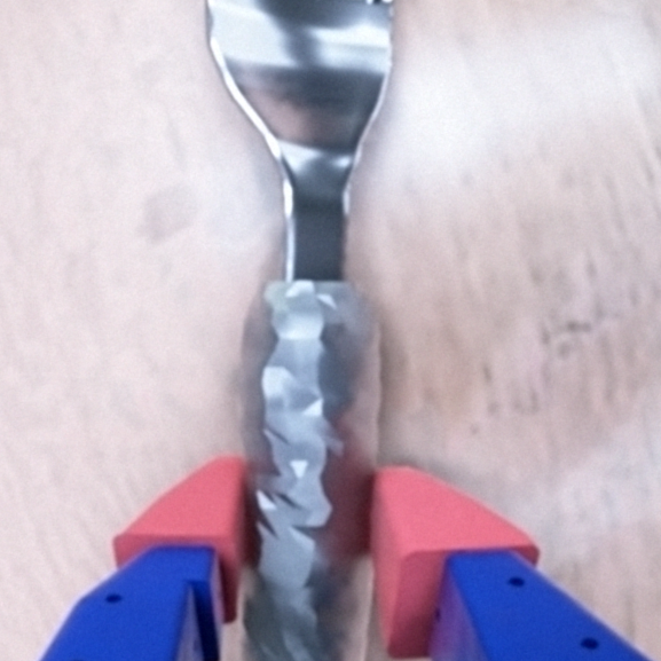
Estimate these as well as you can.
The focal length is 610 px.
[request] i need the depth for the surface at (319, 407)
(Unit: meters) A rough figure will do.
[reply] 0.07 meters.
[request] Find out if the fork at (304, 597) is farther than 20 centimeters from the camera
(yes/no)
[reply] No.
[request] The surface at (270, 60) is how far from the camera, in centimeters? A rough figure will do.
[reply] 7 centimeters.
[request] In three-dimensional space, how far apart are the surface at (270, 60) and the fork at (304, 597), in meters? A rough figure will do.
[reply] 0.07 meters.
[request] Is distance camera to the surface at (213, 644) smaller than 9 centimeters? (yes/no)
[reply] Yes.
